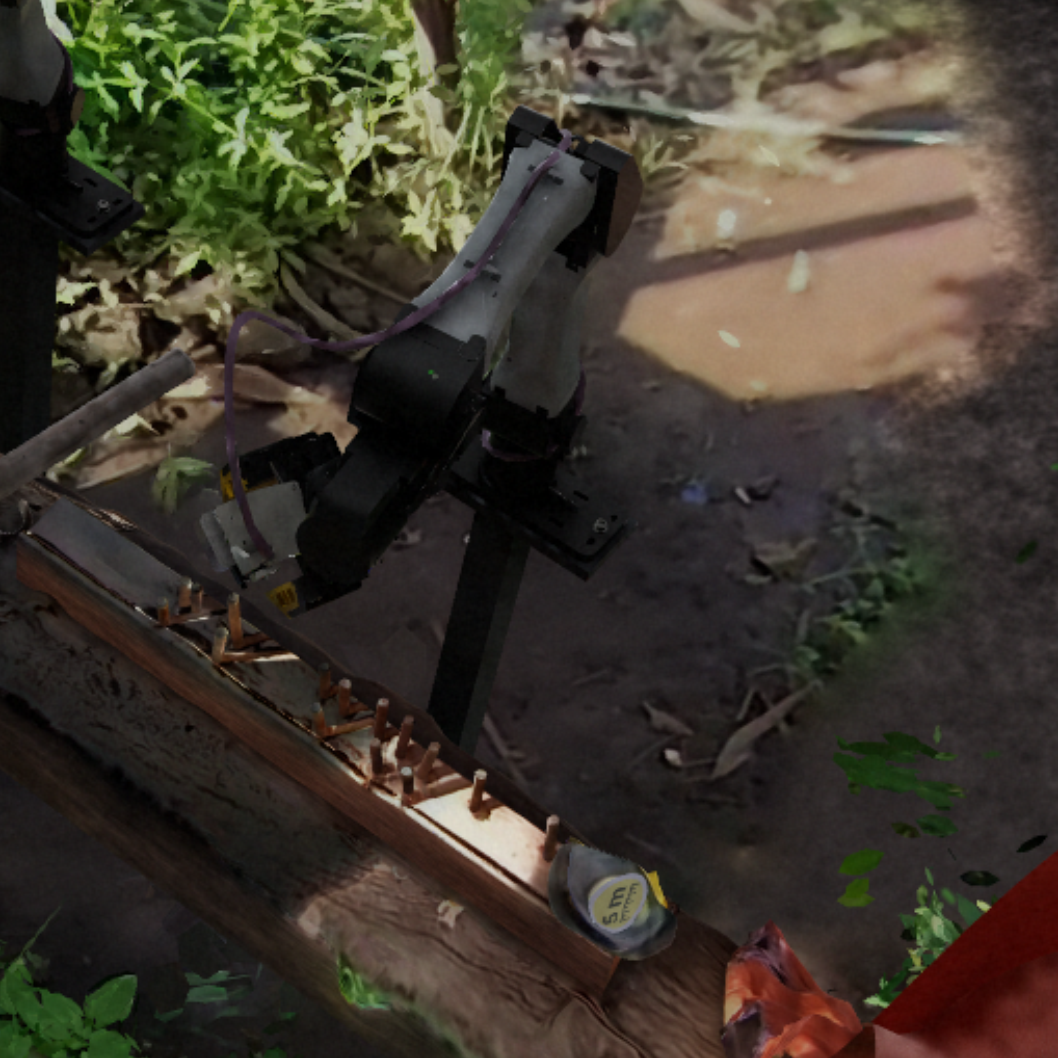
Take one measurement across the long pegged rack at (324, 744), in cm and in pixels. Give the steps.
True span ≈ 7.9 cm
Opposite edges: (298, 781), (357, 699)
Span in pixels = √((357 - 298)² + (781 - 699)²) = 101 px
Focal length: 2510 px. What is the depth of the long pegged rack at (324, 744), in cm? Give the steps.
Distance = focal length · true span / span in pixels = 2510 · 7.9 / 101 = 196.3 cm
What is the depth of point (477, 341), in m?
1.702
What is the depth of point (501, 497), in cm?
215.5
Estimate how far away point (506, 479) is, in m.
2.143
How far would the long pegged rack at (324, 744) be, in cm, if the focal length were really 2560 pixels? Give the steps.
Distance = focal length · true span / span in pixels = 2560 · 7.9 / 101 = 200.2 cm
